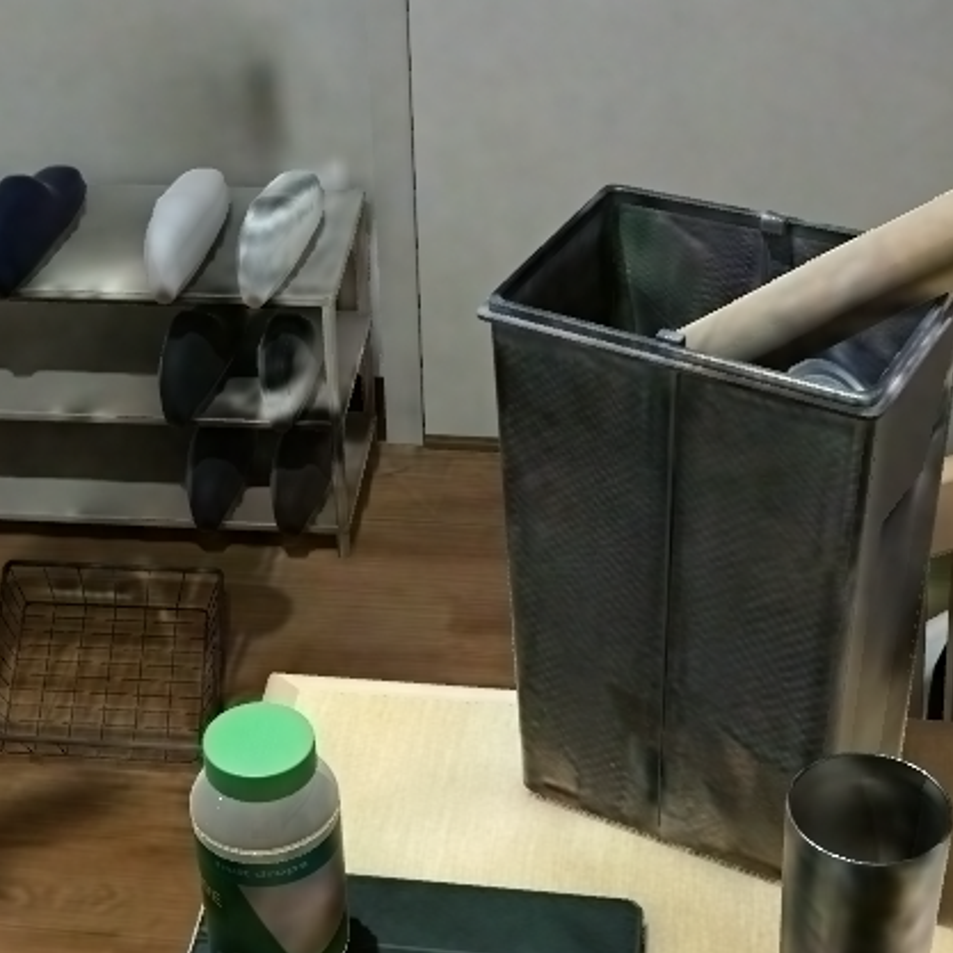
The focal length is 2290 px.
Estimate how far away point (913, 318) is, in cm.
121.9
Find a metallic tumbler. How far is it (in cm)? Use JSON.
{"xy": [842, 867], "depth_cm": 108.9}
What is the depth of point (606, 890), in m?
1.344
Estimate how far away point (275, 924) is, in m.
1.237
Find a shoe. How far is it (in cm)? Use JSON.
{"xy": [206, 474], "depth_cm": 285.6}
